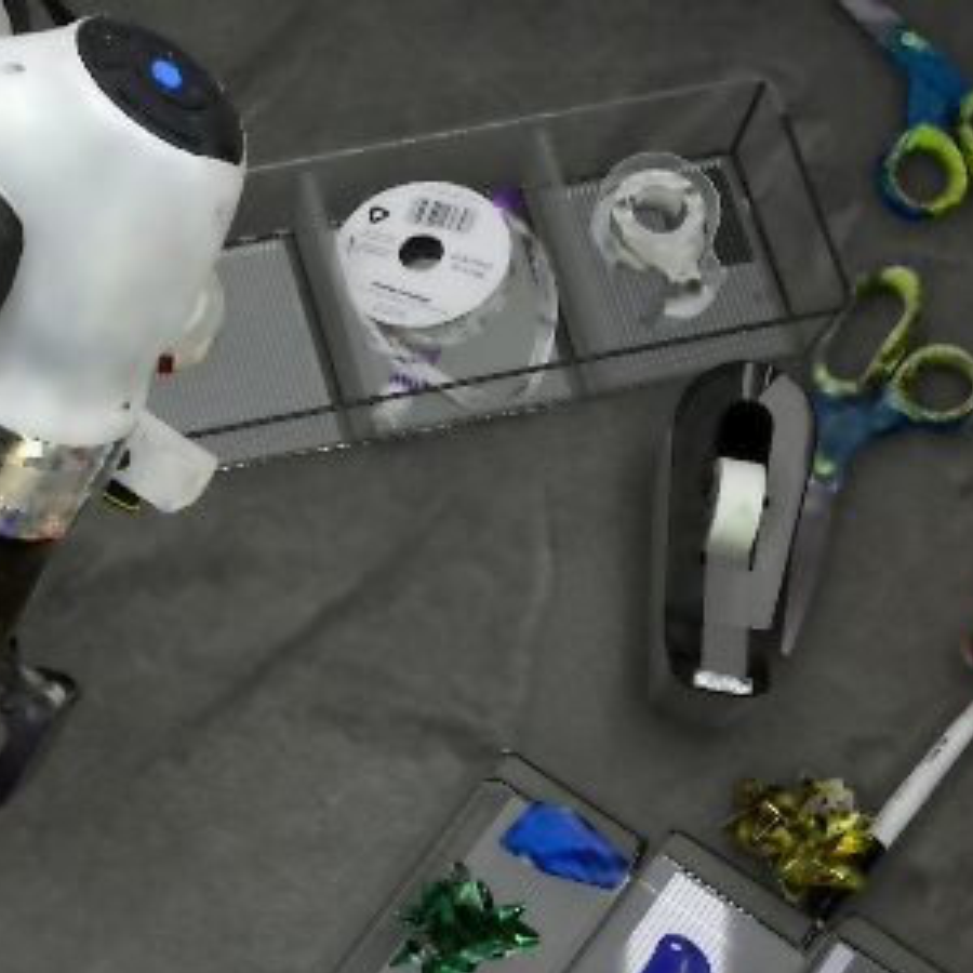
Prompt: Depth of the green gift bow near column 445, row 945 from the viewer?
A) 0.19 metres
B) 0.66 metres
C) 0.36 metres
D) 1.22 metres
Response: D

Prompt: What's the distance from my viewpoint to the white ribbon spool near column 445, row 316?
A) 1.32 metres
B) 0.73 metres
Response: A

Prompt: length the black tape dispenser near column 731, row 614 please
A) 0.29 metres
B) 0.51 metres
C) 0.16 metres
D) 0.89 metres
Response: C

